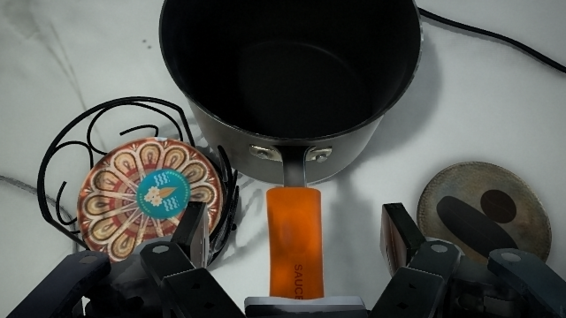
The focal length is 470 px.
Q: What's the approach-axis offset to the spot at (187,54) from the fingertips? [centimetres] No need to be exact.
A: Around 18 centimetres
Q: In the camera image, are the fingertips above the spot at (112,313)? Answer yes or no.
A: Yes
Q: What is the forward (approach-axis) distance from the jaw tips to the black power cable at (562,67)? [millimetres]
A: Around 251 millimetres
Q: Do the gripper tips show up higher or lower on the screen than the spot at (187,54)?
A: Lower
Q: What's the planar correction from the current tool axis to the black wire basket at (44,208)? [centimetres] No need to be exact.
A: Left 15 centimetres / down 3 centimetres
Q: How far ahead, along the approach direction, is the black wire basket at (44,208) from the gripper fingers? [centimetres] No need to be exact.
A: Around 8 centimetres
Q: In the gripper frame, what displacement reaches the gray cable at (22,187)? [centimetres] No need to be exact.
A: Left 21 centimetres / down 5 centimetres / forward 17 centimetres
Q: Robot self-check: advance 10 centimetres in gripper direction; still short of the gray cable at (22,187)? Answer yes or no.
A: Yes
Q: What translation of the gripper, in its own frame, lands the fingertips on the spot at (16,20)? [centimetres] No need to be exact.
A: Left 25 centimetres / up 7 centimetres / forward 28 centimetres
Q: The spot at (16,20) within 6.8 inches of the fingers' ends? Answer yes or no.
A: No
